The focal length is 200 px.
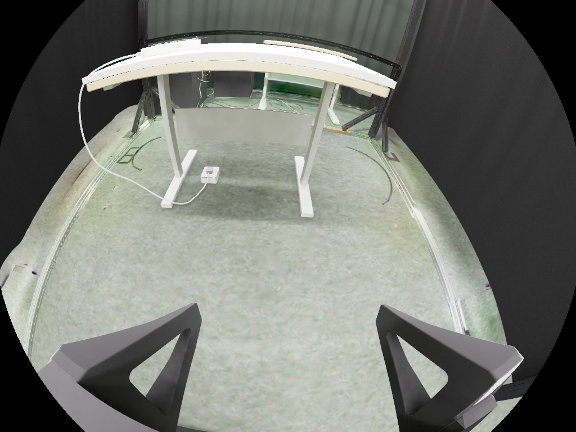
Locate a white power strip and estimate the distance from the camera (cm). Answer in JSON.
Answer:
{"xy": [157, 48], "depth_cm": 31.9}

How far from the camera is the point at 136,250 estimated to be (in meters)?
0.731

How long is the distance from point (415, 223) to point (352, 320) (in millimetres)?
781

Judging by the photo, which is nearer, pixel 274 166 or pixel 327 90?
pixel 327 90

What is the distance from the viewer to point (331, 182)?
1228mm

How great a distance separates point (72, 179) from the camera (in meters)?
0.905

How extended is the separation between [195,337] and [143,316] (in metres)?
0.759

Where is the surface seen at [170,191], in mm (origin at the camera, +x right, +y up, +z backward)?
(-619, 129, -946)

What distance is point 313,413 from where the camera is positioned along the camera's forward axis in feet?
1.485

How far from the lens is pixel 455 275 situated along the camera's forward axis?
89.8cm

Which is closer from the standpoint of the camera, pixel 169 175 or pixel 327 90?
pixel 327 90

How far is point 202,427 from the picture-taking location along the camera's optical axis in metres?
0.360

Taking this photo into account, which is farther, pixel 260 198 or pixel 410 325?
pixel 260 198

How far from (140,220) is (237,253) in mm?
542

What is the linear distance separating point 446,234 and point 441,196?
480 millimetres

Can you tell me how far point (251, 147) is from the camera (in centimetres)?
135.7

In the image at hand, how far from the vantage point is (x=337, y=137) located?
1.674m

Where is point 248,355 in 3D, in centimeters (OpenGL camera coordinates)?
(-13.4, -47.3, -57.0)
